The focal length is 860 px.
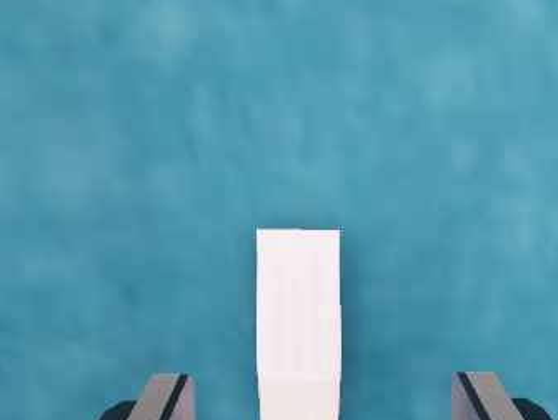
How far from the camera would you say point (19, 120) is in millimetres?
179

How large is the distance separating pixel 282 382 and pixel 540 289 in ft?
0.194

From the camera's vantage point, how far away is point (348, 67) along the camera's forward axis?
0.175 metres

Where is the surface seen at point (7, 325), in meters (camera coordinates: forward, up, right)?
(0.190, -0.025, -0.059)

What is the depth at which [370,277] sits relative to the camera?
185 millimetres

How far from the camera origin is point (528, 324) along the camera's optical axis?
0.611ft

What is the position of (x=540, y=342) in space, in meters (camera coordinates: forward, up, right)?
(0.187, -0.029, 0.057)

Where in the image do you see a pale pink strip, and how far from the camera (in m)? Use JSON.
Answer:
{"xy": [313, 289], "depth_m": 0.181}

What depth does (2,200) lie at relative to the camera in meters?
0.183

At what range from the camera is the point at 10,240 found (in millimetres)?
185

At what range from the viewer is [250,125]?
178mm

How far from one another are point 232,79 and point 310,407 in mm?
73

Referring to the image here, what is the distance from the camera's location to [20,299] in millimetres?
188

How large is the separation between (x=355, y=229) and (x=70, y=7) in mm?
73

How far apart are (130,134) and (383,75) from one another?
0.053 metres
